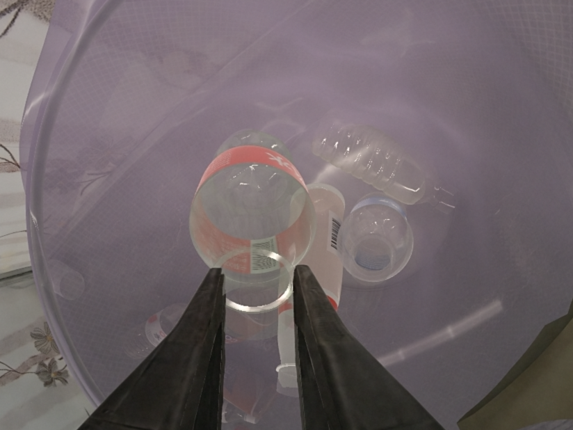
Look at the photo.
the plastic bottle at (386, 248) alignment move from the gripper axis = 3.2 inches right, 1.8 inches down
